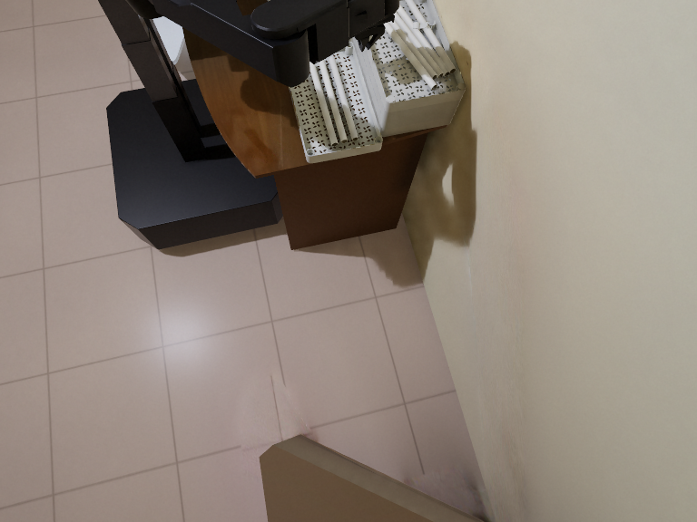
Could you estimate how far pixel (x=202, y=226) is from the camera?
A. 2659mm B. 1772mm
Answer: B.
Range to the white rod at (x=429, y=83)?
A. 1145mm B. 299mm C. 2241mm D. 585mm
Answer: A.
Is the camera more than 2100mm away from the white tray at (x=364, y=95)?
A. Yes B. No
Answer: B.
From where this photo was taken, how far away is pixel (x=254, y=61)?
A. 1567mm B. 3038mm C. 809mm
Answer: C.
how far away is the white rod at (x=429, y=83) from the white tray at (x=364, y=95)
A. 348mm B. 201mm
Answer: B.
